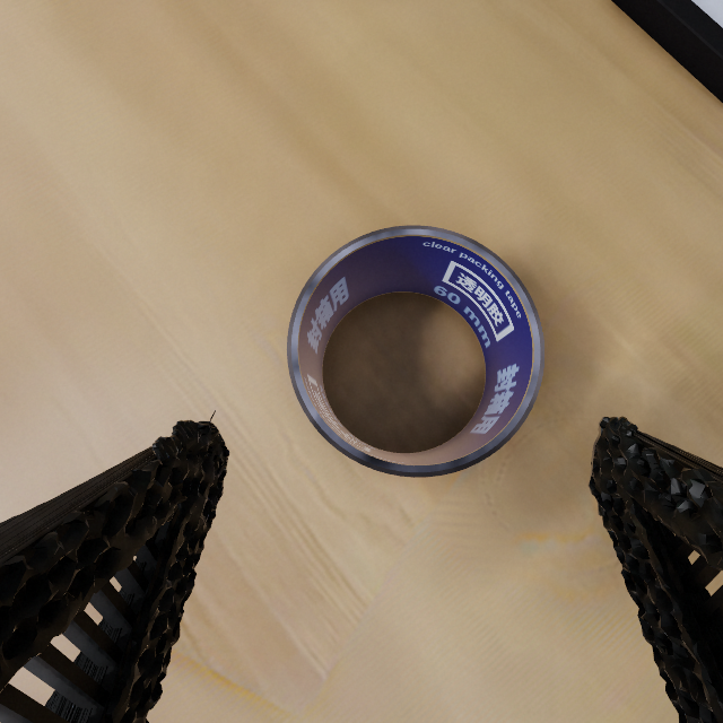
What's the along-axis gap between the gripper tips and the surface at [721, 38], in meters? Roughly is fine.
0.19 m
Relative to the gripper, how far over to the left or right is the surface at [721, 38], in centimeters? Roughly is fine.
17 cm to the right
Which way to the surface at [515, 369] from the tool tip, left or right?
Right
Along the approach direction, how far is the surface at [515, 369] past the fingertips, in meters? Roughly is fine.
0.04 m
